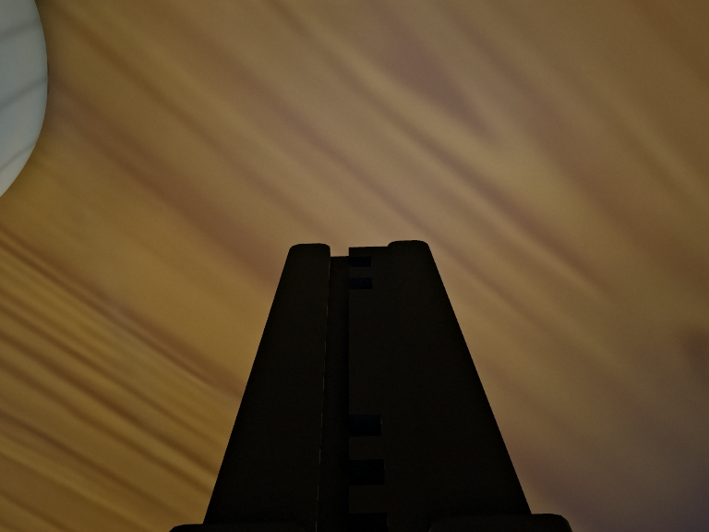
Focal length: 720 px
So how much further back is the spot at pixel <36, 95> than the spot at pixel <395, 435>, then?
(a) 141 mm
(b) 52 mm
(c) 85 mm
(a)
So how much further back is the spot at pixel <14, 6> than the spot at pixel <239, 501>, then?
(a) 131 mm
(b) 272 mm
(a)
need distance the spot at pixel <36, 95> to the spot at pixel <335, 274>
(a) 261 mm
(b) 151 mm
(b)
Please tell me the depth of the spot at pixel <335, 274> as seen from the camera.
(a) 251 mm
(b) 31 mm
(c) 125 mm
(d) 63 mm
(d)
I'd like to know the distance between the spot at pixel <300, 284> and the spot at pixel <239, 501>.
(a) 12 mm
(b) 6 mm
(c) 3 mm
(d) 24 mm
(d)
